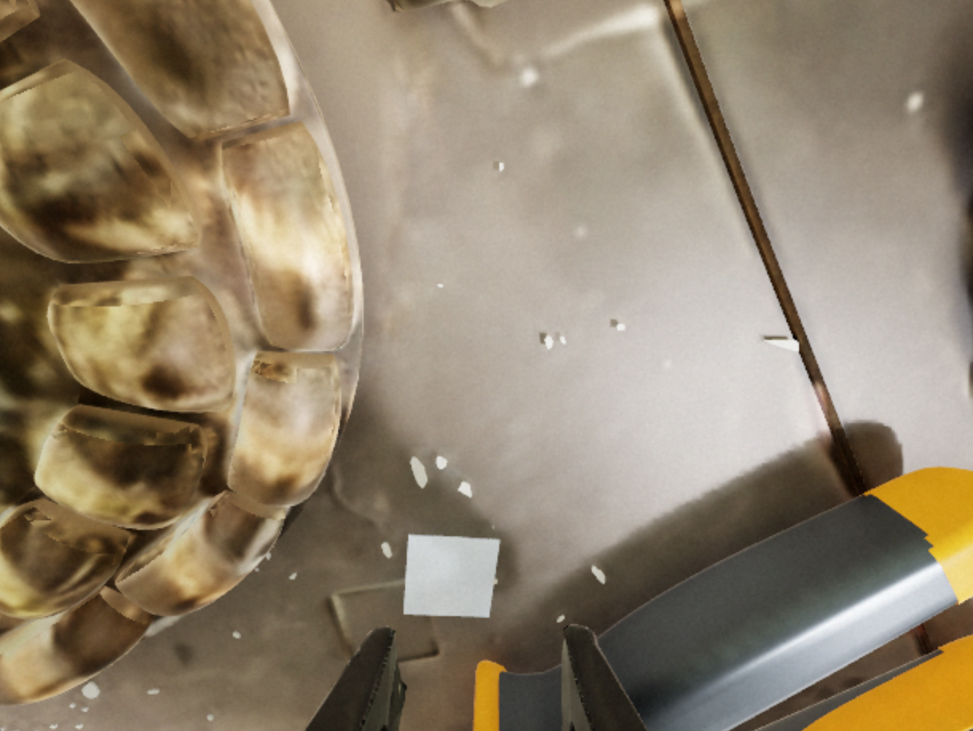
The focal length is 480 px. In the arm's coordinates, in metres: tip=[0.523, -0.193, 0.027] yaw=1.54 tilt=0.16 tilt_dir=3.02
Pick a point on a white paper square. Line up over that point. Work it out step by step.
White paper square: pixel (464, 588)
Going straight down, the gripper lands at: (480, 589)
Error right in the picture ≈ -0.004 m
Error up in the picture ≈ 0.001 m
Picture right, in the arm's axes = (cos(yaw), sin(yaw)) = (cos(1.54), sin(1.54)) = (0.031, 1.000)
Picture up, in the arm's axes = (-sin(yaw), cos(yaw)) = (-1.000, 0.031)
Move = error right · picture right + error up · picture up = -0.004 · (0.031, 1.000) + 0.001 · (-1.000, 0.031) = (-0.001, -0.004) m
Target = tip + move = (0.523, -0.193) + (-0.001, -0.004) = (0.522, -0.197) m
Distance to move = √((-0.001)² + (-0.004)²) = 0.004 m
Lined up already (within 0.02 m)? 0.004 < 0.02, so yes
